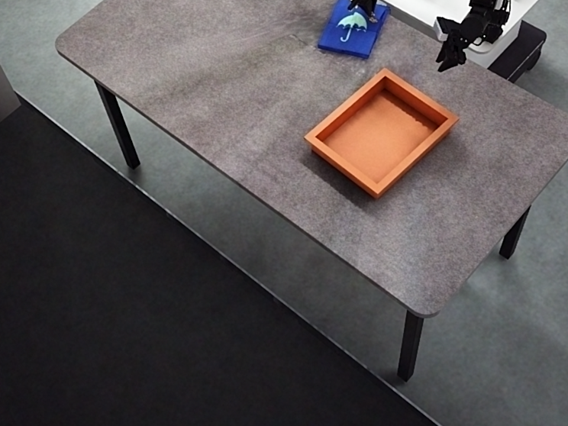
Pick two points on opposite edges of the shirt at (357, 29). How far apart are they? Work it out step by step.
True size ≈ 16.9 cm
Edge pixels: (330, 17), (376, 37)
Size in the image = √((376 − 330)² + (37 − 17)²) = 50 px
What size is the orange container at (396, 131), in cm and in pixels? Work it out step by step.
True size ≈ 34.2 cm
Edge pixels: (338, 170), (421, 92)
Size in the image = √((421 − 338)² + (170 − 92)²) = 114 px
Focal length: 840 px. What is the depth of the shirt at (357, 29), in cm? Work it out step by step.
Depth = focal length × true size ÷ size in the image = 840 × 16.9 ÷ 50 = 283.9 cm
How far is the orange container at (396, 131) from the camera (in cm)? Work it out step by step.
Depth = focal length × true size ÷ size in the image = 840 × 34.2 ÷ 114 = 252.0 cm
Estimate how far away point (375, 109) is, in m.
2.51
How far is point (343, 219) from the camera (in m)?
2.33
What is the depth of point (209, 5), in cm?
281.4
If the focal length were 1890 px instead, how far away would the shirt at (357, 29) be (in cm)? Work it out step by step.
Depth = focal length × true size ÷ size in the image = 1890 × 16.9 ÷ 50 = 638.8 cm
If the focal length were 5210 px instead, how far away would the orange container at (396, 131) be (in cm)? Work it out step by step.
Depth = focal length × true size ÷ size in the image = 5210 × 34.2 ÷ 114 = 1563.0 cm
